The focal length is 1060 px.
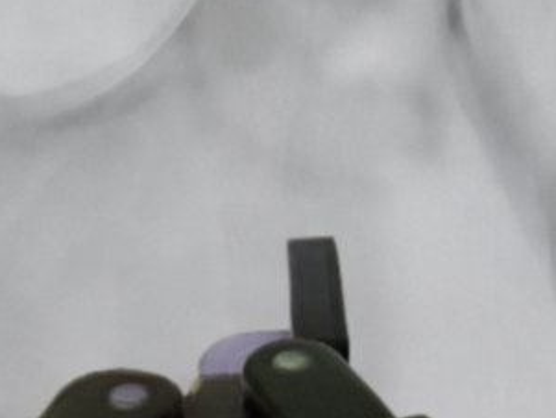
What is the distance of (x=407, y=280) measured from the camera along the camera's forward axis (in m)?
0.455

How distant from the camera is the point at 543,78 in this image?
1.637ft

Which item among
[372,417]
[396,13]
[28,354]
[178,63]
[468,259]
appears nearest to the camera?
[372,417]

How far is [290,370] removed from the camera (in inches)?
4.67

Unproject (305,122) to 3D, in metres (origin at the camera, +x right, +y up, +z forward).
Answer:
(0.013, 0.041, 0.510)

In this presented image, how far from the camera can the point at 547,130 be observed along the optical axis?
1.617 ft

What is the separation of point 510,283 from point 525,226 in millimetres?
39

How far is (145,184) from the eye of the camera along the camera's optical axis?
48.4 cm

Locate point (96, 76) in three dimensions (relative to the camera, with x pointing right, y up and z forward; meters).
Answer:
(-0.072, 0.052, 0.427)

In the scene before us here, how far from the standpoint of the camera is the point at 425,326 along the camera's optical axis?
0.426 m

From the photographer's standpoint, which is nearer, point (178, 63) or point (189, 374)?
point (189, 374)

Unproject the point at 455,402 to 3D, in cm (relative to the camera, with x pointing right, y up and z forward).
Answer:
(6.5, -7.1, 38.6)

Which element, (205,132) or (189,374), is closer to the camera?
(189,374)

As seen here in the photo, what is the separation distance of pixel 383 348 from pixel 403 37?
0.695ft

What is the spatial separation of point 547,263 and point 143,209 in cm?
17.8

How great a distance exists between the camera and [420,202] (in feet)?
1.689

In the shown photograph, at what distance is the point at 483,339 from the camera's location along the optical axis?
42.5cm

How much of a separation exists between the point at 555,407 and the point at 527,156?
15.8 centimetres

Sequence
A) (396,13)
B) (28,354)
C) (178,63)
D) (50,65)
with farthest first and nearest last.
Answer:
(178,63), (396,13), (50,65), (28,354)

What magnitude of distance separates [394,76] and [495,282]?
13.5cm

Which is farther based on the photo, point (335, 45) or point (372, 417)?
point (335, 45)

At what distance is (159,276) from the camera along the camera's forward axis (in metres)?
0.421

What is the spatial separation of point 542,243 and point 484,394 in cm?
10.5
